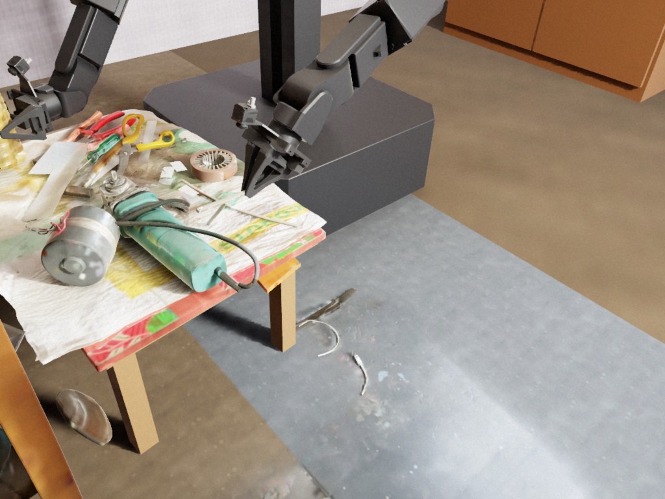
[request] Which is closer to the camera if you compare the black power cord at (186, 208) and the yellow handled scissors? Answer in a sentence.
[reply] That would be the black power cord.
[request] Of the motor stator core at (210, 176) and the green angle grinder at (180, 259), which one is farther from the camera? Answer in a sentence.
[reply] The motor stator core is the farther one.
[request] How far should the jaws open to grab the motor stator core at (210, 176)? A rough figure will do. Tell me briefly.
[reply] 9 centimetres wide.
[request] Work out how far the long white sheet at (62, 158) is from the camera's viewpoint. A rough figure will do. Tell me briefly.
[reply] Somewhere near 112 centimetres.
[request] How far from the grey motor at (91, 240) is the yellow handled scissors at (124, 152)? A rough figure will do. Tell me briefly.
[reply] Roughly 37 centimetres in a straight line.
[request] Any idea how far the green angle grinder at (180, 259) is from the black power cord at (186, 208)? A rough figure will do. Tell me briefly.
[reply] Best guess: 17 centimetres.
